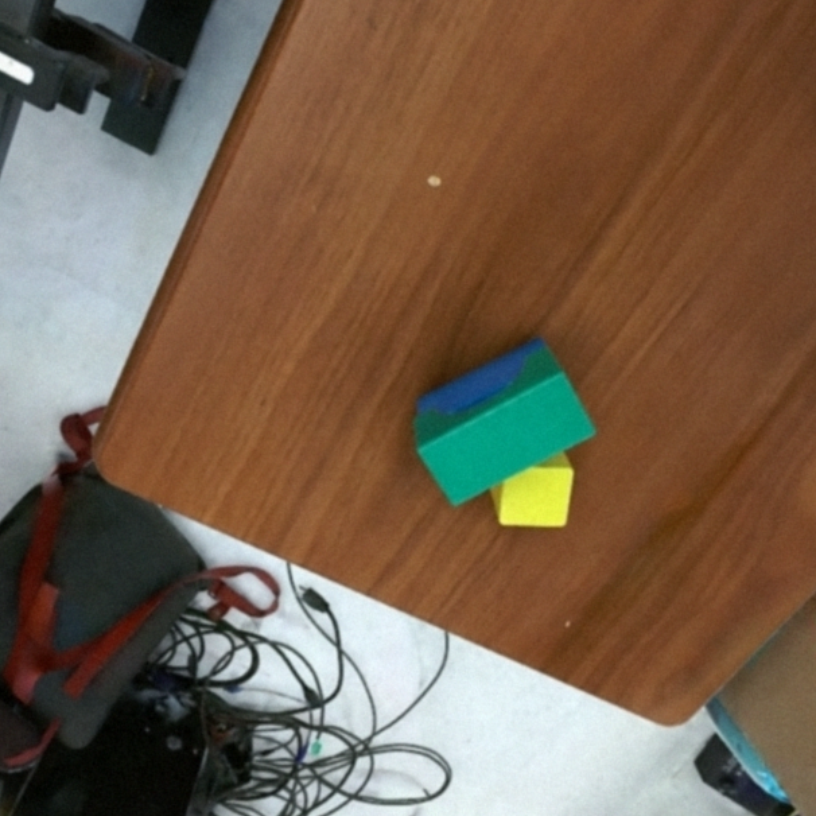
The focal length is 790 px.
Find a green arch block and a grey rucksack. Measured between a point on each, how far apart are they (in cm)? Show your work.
Green arch block: pixel (516, 426), depth ≈ 28.4 cm
Grey rucksack: pixel (69, 621), depth ≈ 108.5 cm
Difference across the image ≈ 52.8 cm
Depth difference = 108.5 − 28.4 = 80.1 cm
Total distance = √(difference across the image² + depth difference²) = √(52.8² + 80.1²) = 95.9 cm
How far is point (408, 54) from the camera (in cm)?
28.5
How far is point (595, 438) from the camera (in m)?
0.351
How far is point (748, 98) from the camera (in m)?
0.290
